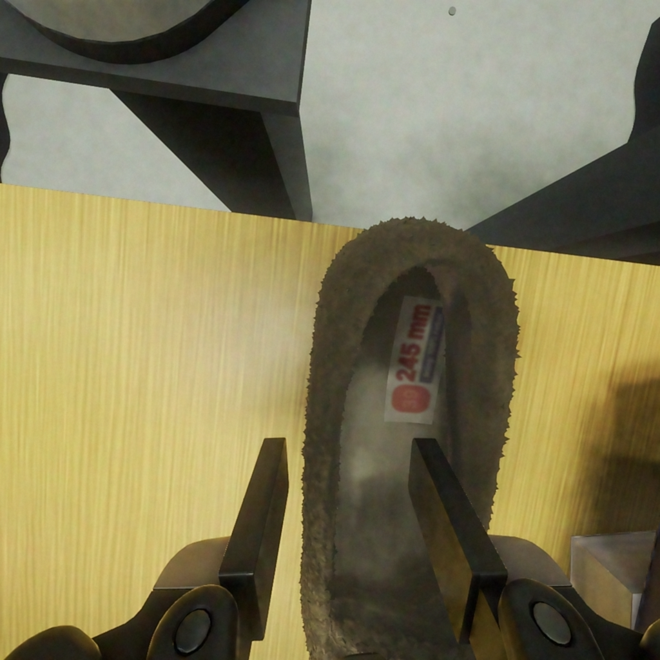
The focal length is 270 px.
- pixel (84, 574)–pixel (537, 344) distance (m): 0.319
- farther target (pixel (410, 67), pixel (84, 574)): pixel (410, 67)
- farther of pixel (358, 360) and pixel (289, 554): pixel (289, 554)
